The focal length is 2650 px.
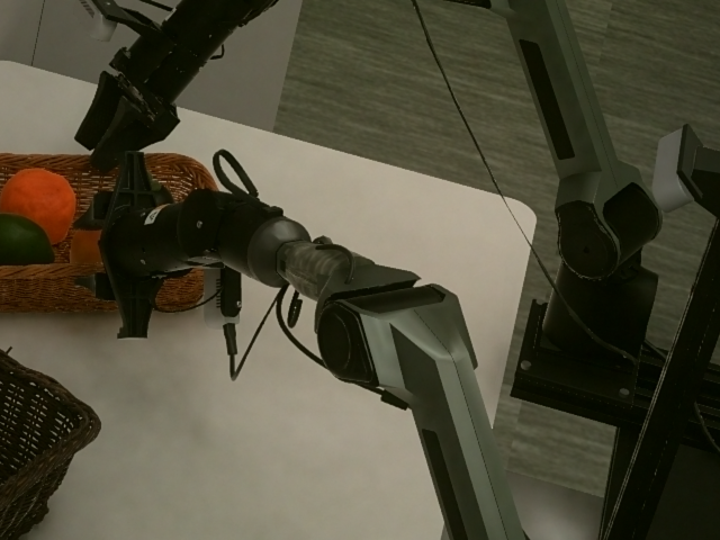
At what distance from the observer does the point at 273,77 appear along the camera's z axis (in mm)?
3291

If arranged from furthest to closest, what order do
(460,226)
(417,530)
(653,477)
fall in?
(460,226)
(417,530)
(653,477)

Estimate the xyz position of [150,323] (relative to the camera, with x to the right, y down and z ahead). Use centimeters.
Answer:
(-19.6, 5.0, 247.2)

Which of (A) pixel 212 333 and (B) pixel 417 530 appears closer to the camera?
(B) pixel 417 530

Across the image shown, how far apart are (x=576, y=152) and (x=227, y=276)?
34.2 centimetres

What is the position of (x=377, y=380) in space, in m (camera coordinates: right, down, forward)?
(0.013, 0.081, 1.946)

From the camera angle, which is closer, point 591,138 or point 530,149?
point 591,138

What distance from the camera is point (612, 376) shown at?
8.062ft

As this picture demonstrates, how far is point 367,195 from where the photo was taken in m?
2.726

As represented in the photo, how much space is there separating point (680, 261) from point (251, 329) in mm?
1755

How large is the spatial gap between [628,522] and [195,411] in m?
0.422

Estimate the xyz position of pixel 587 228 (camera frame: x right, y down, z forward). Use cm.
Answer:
(20.4, -3.7, 236.9)

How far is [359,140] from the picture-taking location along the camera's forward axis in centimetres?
423.5

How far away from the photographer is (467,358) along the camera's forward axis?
1.944m

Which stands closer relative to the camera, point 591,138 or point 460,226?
point 591,138

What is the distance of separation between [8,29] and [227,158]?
0.718m

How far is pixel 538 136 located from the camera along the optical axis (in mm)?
4360

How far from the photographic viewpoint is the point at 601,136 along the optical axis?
7.817 ft

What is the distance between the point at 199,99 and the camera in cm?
321.6

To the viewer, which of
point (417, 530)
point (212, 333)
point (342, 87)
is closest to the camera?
point (417, 530)

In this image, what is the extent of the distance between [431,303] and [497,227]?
737mm

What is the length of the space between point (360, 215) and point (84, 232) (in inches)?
13.81

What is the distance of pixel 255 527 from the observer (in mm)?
2270
